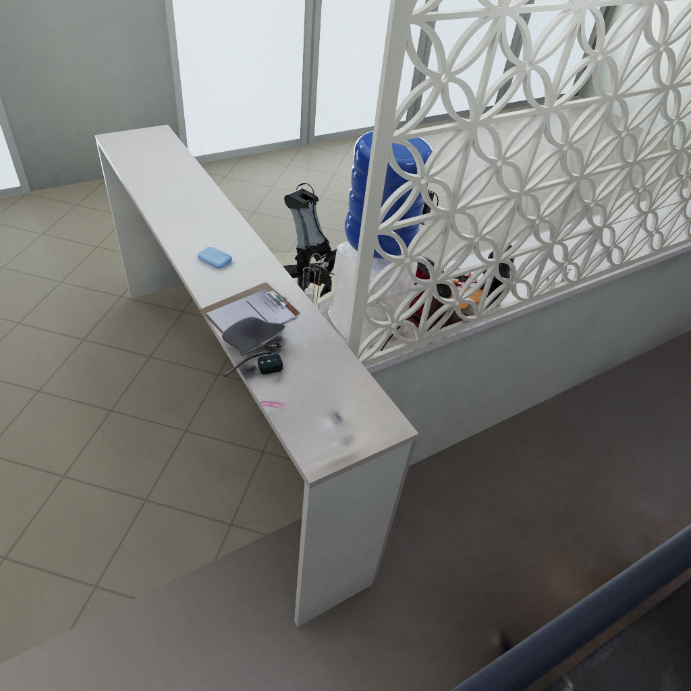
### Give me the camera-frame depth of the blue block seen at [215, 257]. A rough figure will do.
Around 2.5 m.

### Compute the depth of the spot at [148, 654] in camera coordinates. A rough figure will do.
It's about 2.5 m away.

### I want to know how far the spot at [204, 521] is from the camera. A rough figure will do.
2.9 m or so.

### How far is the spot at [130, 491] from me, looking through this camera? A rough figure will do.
Around 3.0 m.

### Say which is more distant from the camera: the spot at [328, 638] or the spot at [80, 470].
I think the spot at [80, 470].

